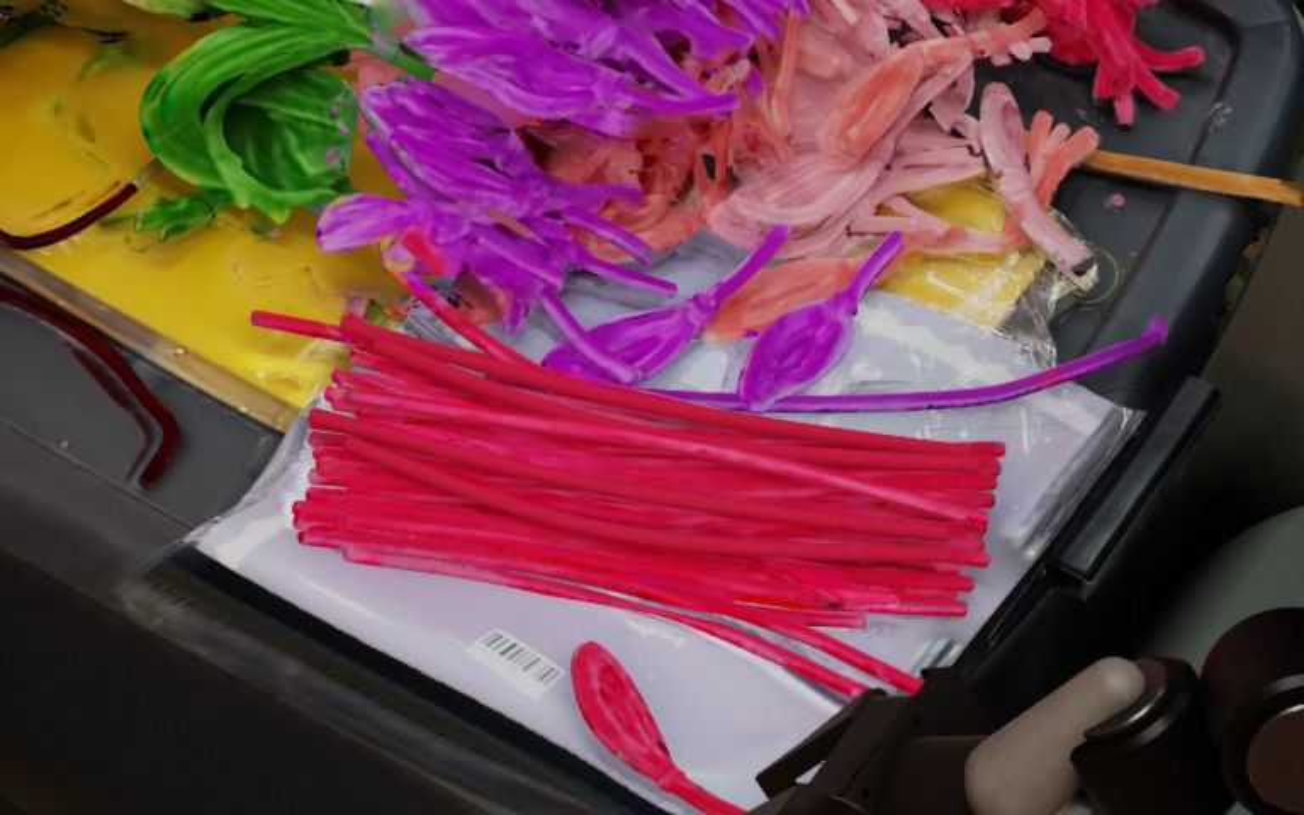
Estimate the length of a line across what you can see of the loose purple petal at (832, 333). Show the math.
True size: about 2.9 cm
Edges: (809, 302), (847, 352)
Size in the image = sqrt((847 - 809)^2 + (352 - 302)^2) = 63 px
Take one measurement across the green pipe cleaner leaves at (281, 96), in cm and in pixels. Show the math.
True size: about 11.5 cm
Edges: (202, 223), (339, 4)
Size in the image = sqrt((339 - 202)^2 + (223 - 4)^2) = 258 px
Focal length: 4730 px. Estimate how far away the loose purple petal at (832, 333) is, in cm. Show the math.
Distance = focal length * true size / size in the image = 4730 * 2.9 / 63 = 217.7 cm
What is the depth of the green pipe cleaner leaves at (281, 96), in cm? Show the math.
Distance = focal length * true size / size in the image = 4730 * 11.5 / 258 = 210.8 cm
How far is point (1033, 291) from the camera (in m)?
2.07
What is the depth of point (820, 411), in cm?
202.8
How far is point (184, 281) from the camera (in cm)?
209.0
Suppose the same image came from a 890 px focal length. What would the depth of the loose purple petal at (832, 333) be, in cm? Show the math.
Distance = focal length * true size / size in the image = 890 * 2.9 / 63 = 41.0 cm
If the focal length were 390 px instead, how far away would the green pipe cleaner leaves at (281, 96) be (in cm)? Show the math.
Distance = focal length * true size / size in the image = 390 * 11.5 / 258 = 17.4 cm
